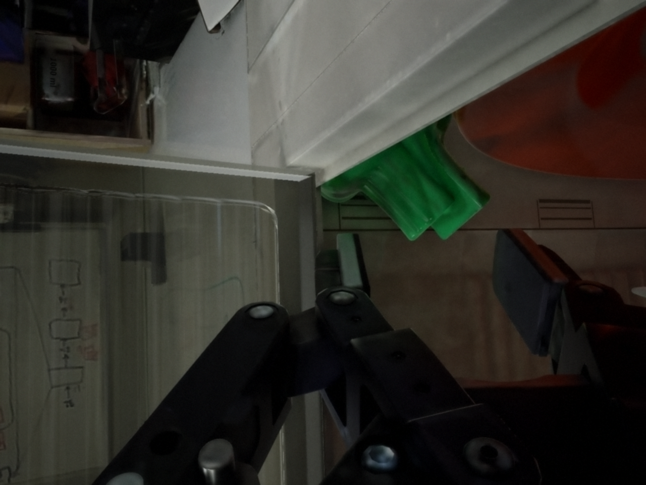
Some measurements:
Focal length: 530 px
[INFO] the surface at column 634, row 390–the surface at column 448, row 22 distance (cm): 6.5
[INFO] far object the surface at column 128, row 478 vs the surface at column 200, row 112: surface at column 200, row 112
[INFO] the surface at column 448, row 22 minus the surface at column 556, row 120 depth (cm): -10.2
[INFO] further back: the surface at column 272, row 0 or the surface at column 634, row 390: surface at column 272, row 0
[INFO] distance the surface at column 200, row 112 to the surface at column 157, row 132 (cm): 51.6
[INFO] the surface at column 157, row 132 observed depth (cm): 184.1
